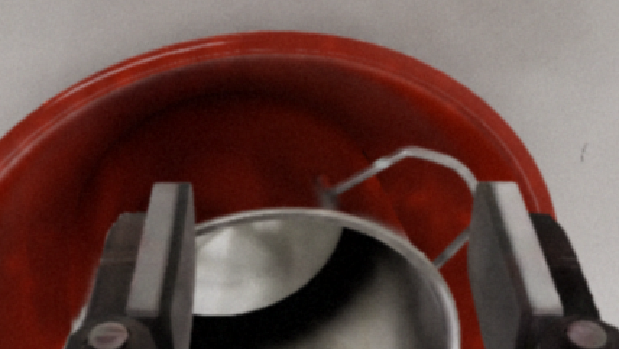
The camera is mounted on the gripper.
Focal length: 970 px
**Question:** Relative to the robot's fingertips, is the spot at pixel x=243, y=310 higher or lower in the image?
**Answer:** Lower.

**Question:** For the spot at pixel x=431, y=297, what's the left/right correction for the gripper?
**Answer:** Right: 27 millimetres.

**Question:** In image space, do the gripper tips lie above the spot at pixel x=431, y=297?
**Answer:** Yes.

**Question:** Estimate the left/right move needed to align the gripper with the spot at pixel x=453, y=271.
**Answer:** Right: 40 millimetres.

